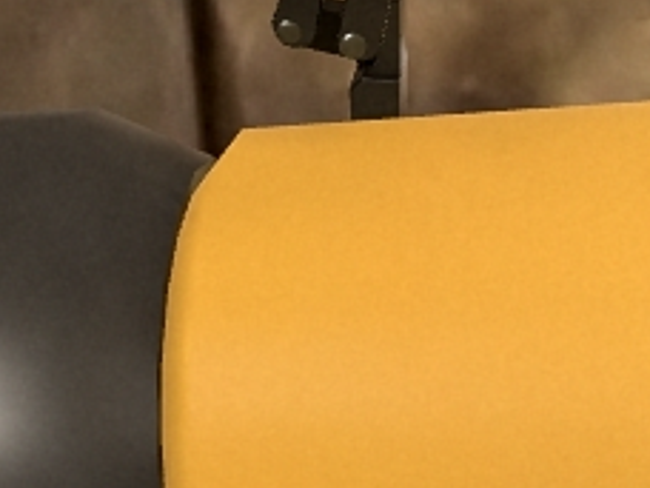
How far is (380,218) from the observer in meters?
0.176

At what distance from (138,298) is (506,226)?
0.044 meters

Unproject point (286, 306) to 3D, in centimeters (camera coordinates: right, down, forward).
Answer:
(-0.4, 0.7, 17.2)

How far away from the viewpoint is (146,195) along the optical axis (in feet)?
0.619

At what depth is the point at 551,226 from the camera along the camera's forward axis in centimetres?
17.1

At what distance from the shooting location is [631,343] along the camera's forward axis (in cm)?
16.3

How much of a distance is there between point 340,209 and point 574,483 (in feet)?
0.137

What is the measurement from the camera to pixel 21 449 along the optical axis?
17.1cm

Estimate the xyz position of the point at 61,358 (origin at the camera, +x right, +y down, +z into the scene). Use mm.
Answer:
(-30, 13, 173)

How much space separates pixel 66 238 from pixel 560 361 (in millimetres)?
60

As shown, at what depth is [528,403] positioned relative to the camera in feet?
0.537

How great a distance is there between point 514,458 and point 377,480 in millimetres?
15

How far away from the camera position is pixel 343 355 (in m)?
0.168

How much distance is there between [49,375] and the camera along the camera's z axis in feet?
0.566

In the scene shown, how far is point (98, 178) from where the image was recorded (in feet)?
0.618

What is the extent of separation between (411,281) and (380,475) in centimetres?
2.2

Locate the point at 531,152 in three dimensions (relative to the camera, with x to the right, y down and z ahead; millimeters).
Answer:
(25, -11, 180)

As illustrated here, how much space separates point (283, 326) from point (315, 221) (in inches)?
0.56
